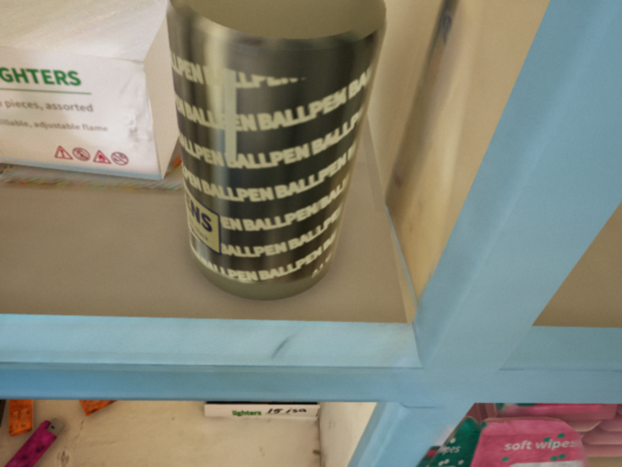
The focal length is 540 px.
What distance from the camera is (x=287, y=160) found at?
22.3cm

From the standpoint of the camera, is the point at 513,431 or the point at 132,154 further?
the point at 513,431

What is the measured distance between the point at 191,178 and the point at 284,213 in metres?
0.048

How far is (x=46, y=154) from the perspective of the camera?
33.9 centimetres

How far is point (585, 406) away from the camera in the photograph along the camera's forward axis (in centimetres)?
53.3

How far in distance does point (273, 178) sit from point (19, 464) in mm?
521

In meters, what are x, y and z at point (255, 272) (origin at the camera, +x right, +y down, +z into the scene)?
(-0.029, 0.020, 0.278)

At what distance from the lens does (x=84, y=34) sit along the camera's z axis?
298 mm

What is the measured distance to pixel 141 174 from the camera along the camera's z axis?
34.8cm

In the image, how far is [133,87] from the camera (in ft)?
0.980

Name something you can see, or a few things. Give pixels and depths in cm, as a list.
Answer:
- magenta lighter [35,444]: 58.3 cm
- orange lighter [17,423]: 59.6 cm

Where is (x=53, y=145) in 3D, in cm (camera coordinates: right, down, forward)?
(-16.0, -5.5, 33.3)

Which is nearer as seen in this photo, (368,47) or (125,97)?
(368,47)

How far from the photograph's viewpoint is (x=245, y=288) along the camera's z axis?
0.948 ft

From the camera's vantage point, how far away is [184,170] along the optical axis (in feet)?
0.854

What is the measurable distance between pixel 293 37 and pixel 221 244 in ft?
0.380

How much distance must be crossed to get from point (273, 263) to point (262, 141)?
7.8cm

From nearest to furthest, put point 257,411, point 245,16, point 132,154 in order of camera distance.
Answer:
1. point 245,16
2. point 132,154
3. point 257,411
